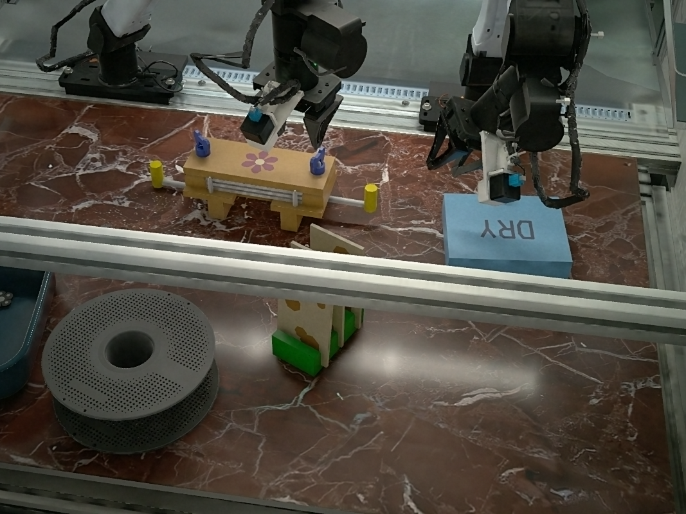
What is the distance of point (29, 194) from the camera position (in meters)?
1.387

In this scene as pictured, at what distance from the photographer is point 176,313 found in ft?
3.702

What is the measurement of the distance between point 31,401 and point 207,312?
0.804ft

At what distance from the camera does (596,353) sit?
1.184 meters

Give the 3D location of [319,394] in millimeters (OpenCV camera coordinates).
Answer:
(-29, 166, 1128)

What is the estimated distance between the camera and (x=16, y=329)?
119.2 centimetres

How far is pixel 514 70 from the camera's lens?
1127 mm

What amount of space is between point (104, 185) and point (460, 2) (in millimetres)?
823

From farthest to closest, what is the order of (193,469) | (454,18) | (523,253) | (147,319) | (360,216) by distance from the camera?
(454,18), (360,216), (523,253), (147,319), (193,469)

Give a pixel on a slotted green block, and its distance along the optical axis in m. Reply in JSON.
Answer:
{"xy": [285, 344], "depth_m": 1.141}

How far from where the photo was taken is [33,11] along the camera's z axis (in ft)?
5.802

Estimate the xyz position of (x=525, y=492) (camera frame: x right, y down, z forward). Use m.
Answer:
(0.203, 0.262, 1.035)

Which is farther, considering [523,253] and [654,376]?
[523,253]

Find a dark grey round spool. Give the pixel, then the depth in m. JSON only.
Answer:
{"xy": [108, 362], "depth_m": 1.071}

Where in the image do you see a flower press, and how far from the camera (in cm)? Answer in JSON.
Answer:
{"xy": [288, 215], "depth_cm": 131.8}

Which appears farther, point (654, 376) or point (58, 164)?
point (58, 164)

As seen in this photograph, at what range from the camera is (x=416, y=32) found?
1741mm

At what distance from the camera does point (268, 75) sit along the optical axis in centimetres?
122.7

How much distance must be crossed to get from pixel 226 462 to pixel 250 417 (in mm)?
68

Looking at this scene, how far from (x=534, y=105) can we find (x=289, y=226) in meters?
0.425
